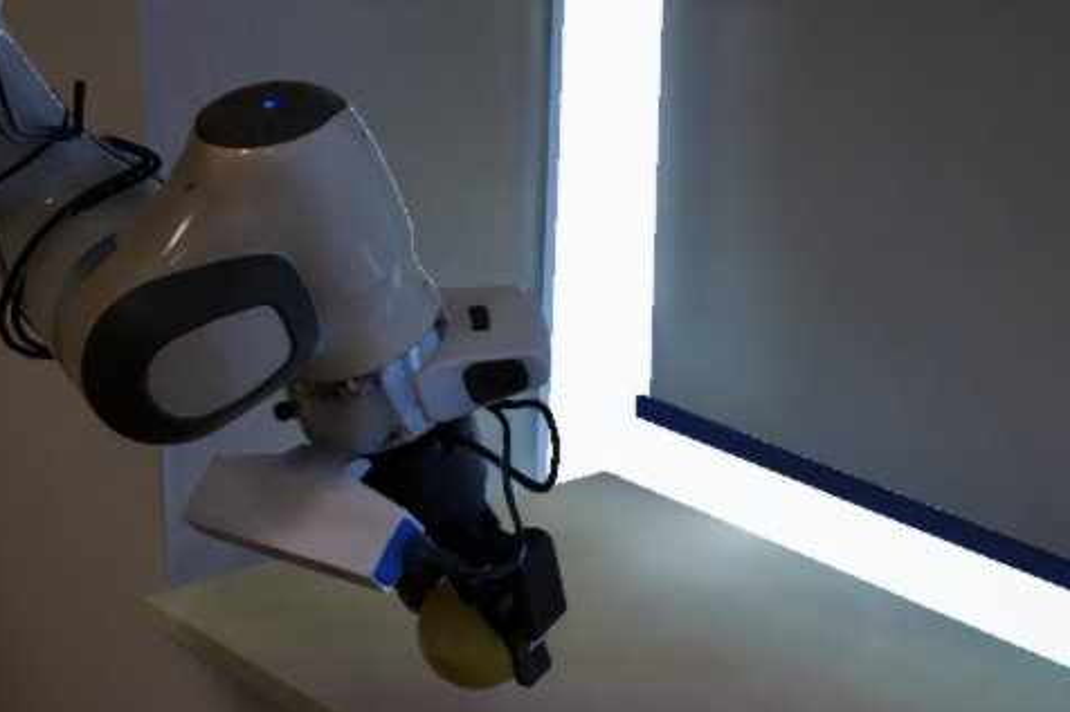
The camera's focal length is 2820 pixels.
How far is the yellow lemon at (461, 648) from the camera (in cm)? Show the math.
Actual span ≈ 5.7 cm
Endpoints: (424, 602), (493, 687)
Span in the image = sqrt((493 - 424)^2 + (687 - 602)^2) = 109 px
Distance = focal length * actual span / span in the image = 2820 * 5.7 / 109 = 147.5 cm
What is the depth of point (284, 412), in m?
1.398
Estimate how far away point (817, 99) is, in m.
1.702
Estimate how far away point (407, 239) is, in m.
1.331
